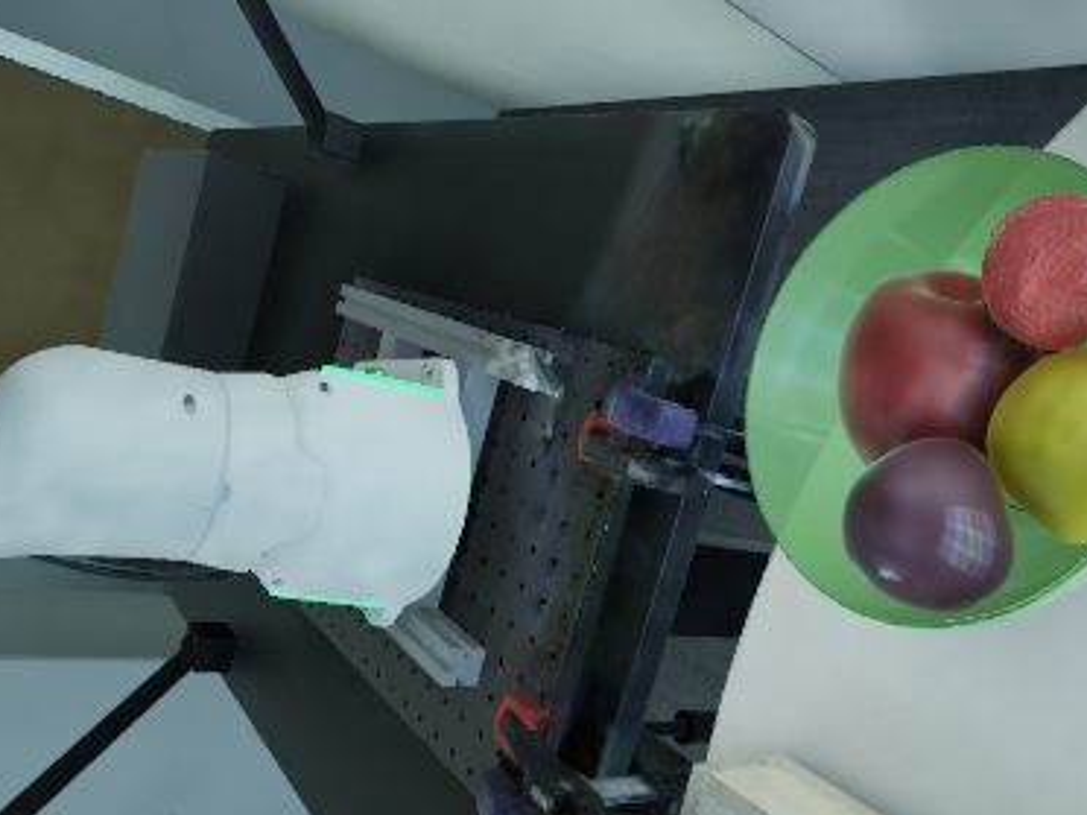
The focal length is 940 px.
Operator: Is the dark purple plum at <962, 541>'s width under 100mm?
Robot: Yes
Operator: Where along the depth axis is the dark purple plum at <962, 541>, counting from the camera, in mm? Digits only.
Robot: 276
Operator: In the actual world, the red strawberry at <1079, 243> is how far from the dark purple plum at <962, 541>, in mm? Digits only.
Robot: 90
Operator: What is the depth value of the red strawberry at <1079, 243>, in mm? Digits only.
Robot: 262
